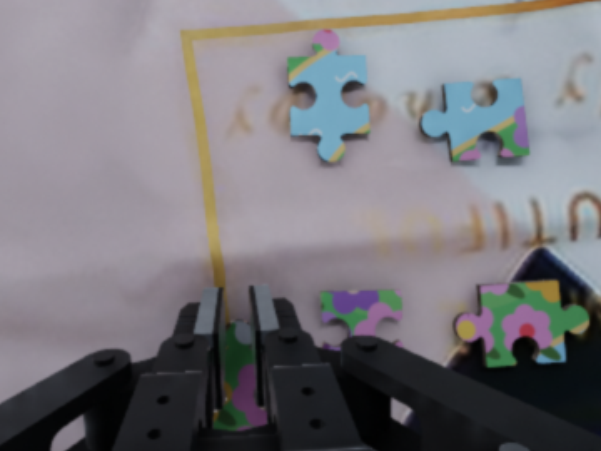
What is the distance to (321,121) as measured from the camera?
17.1cm

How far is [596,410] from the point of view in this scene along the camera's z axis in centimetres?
19.2

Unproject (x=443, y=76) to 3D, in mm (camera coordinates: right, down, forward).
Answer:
(55, -59, 181)

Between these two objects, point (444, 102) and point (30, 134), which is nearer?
point (30, 134)

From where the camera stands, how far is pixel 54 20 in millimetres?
160

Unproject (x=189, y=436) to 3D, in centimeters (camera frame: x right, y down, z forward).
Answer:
(-1.8, 3.3, 7.4)

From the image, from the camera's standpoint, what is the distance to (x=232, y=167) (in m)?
0.169

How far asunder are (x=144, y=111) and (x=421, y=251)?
4.61 inches

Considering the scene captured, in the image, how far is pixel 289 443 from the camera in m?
0.073

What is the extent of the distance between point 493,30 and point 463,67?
0.063ft

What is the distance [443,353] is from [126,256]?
0.124m

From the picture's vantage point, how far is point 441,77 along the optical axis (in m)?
0.181

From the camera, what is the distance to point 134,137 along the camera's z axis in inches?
6.45

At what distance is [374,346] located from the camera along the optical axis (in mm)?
111

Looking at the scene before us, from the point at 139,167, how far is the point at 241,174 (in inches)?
1.50

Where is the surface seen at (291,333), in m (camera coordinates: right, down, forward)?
(-0.003, 0.026, 0.116)

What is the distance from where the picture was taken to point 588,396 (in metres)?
0.191

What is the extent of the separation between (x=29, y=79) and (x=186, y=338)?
0.390ft

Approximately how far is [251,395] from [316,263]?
51 mm
